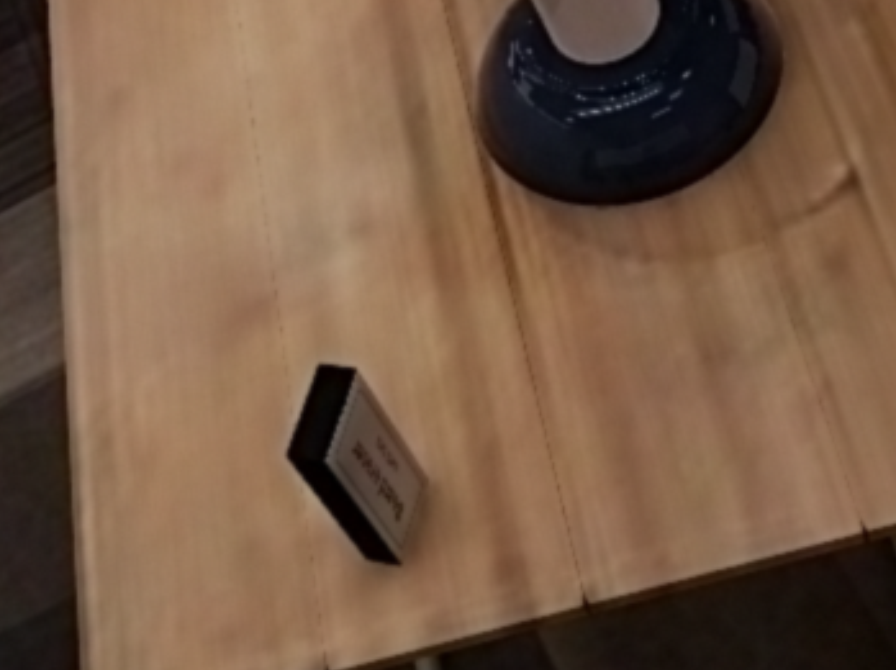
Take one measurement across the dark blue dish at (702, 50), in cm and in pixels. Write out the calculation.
Physical span: about 19.6 cm
Edges: (480, 136), (777, 21)
Span in pixels = sqrt((777 - 480)^2 + (136 - 21)^2) = 318 px
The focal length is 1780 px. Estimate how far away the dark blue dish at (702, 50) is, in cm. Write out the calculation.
Distance from the camera = focal length * physical span / span in pixels = 1780 * 19.6 / 318 = 109.7 cm
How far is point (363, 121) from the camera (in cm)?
119.7
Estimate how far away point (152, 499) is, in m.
1.099
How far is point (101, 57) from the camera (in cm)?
131.6
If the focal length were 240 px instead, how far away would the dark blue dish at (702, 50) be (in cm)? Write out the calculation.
Distance from the camera = focal length * physical span / span in pixels = 240 * 19.6 / 318 = 14.8 cm
